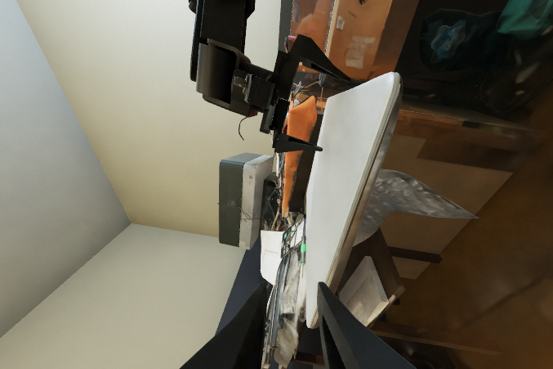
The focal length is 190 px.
**Question:** My fingers vs the silver laptop at x=348, y=188: how far apart, left to right?
**Answer:** 4.5 cm right

**Question:** Compute the x-y correction (tool frame, no approach) needed to point the gripper at the spot at pixel x=376, y=163.
**Answer:** 5.7 cm right, 6.1 cm up

**Question:** How far would my fingertips travel in a straight line to get to the spot at pixel x=352, y=150?
**Answer:** Roughly 11.6 cm

**Question:** How far ahead of the fingertips is the silver laptop at x=348, y=188, measured along the gripper's pointing direction?
**Answer:** Roughly 6.3 cm

**Question:** Does the direction the gripper faces take it within 4 cm of the spot at pixel x=314, y=290? Write 1 for yes and 0 for no.
**Answer:** 0

**Question:** How far should I advance the hand so its fingertips are level with the spot at pixel x=376, y=163?
**Answer:** Roughly 4.7 cm

**Question:** how far forward must the claw go to be level with the spot at pixel x=314, y=290
**Answer:** Roughly 8.3 cm

